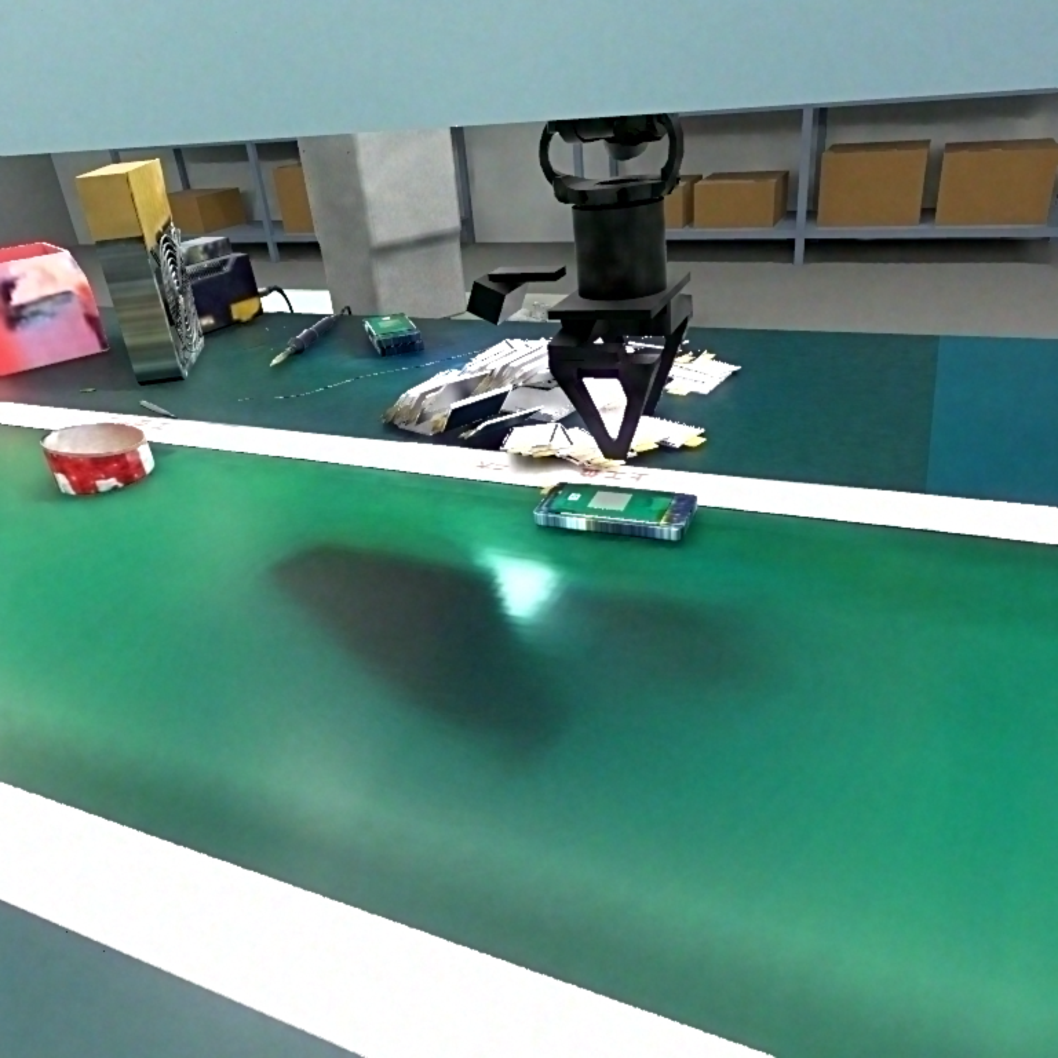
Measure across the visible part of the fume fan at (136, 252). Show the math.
Real size ~ 24.3 cm
Edge pixels: (115, 164), (169, 381)
Size in pixels = sqrt((169 - 115)**2 + (381 - 164)**2) = 224 px
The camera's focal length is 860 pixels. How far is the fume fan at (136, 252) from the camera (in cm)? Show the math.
Distance = focal length * real size / size in pixels = 860 * 24.3 / 224 = 93.3 cm
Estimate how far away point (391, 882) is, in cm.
36.9
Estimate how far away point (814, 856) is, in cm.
36.3
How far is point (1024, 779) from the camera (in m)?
0.390
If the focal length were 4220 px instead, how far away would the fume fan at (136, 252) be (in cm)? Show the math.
Distance = focal length * real size / size in pixels = 4220 * 24.3 / 224 = 457.8 cm
